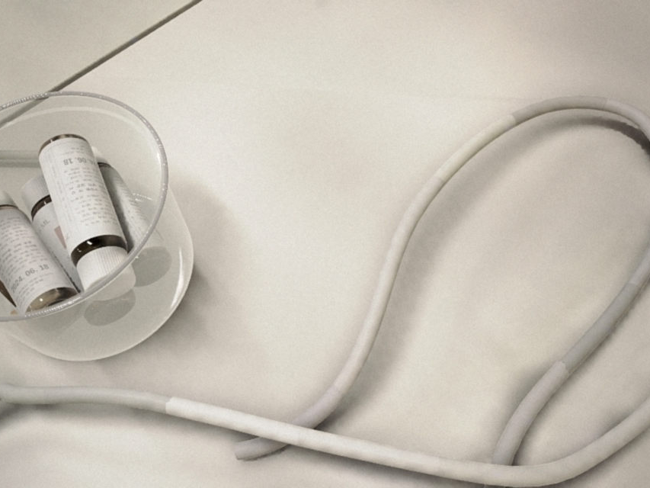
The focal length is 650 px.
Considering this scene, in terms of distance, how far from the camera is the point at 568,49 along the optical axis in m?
0.39

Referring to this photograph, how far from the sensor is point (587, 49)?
0.39 meters

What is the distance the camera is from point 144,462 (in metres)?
0.29

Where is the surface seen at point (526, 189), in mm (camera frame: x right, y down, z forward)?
(105, -28, 342)

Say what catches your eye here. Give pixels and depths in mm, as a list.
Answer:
- light grey cable (587, 342): 287 mm
- small bottle (65, 162): 285 mm

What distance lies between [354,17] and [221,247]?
18.0cm

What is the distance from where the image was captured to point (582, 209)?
0.33 m

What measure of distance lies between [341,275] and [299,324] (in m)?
0.03

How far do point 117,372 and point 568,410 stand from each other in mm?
206

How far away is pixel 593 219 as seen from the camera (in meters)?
0.33

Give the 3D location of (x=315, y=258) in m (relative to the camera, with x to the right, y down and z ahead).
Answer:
(-0.005, 0.008, 0.332)

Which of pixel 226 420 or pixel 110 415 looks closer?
pixel 226 420

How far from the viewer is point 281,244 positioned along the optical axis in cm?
33.8

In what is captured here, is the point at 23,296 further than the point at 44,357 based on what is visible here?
No

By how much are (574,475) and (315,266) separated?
149mm

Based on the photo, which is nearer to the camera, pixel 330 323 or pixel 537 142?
pixel 330 323

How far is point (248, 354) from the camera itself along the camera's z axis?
1.014ft

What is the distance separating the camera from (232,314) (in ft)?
1.05
